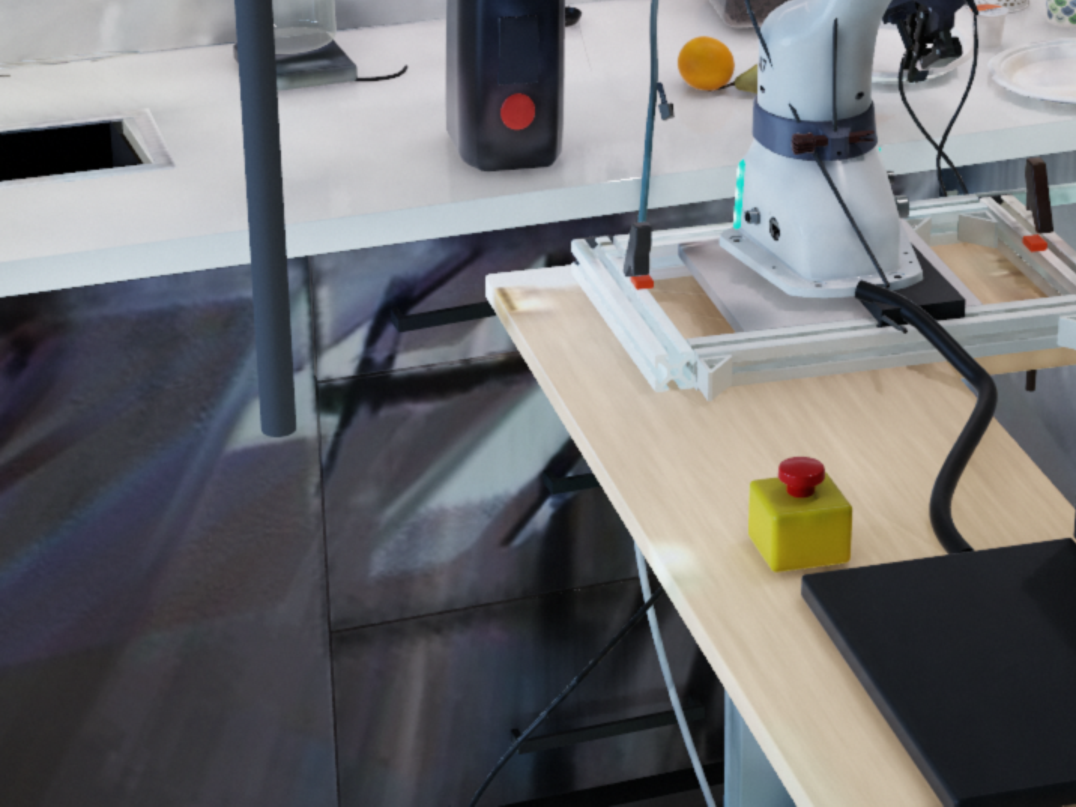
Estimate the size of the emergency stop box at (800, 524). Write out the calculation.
Actual size ≈ 9.3 cm
Endpoints: (800, 457), (800, 569)
Apparent size = 569 - 457 = 112 px
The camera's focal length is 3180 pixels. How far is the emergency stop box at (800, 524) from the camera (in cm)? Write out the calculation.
Distance from the camera = focal length * actual size / apparent size = 3180 * 9.3 / 112 = 264.1 cm
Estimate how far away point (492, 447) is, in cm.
354.9
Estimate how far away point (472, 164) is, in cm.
348.8
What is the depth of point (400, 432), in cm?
349.8
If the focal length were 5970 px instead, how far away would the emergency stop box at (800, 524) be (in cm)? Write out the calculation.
Distance from the camera = focal length * actual size / apparent size = 5970 * 9.3 / 112 = 495.7 cm
